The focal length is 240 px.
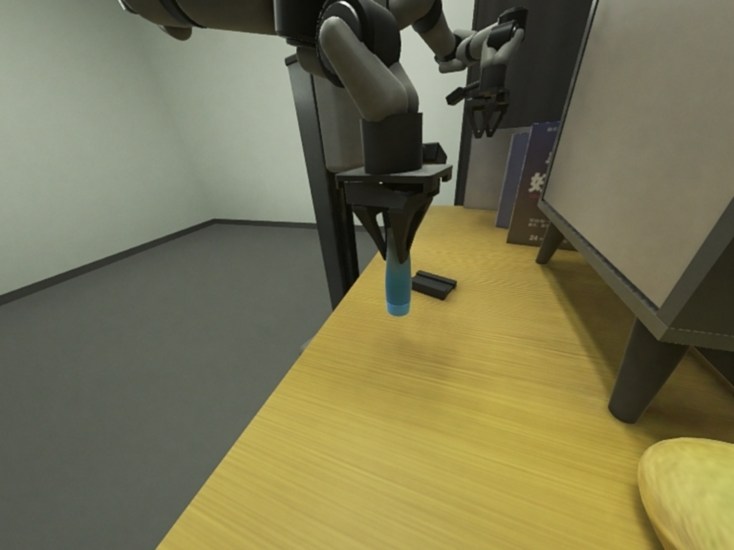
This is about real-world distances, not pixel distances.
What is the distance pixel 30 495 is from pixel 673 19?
188.8 cm

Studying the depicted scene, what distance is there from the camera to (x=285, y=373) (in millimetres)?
1230

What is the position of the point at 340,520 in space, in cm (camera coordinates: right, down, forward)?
(-2.2, 20.3, 20.1)

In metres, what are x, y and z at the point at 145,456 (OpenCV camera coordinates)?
(-0.859, 0.707, 0.943)

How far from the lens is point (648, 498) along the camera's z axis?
171 millimetres

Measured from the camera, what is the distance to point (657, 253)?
0.650 feet

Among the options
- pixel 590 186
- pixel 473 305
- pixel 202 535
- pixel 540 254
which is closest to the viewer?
pixel 202 535

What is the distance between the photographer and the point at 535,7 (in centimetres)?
106.2

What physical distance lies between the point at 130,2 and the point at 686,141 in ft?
1.763

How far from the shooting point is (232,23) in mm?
238

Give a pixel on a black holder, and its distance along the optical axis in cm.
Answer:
(423,279), 49.9 cm

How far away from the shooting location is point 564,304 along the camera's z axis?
16.20 inches

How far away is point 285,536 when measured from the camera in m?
0.195

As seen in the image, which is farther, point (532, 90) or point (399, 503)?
point (532, 90)

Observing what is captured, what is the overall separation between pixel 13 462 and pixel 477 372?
70.23 inches

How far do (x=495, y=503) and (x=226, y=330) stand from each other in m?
1.695

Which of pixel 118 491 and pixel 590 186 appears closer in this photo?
pixel 590 186

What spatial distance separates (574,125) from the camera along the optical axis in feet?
1.228
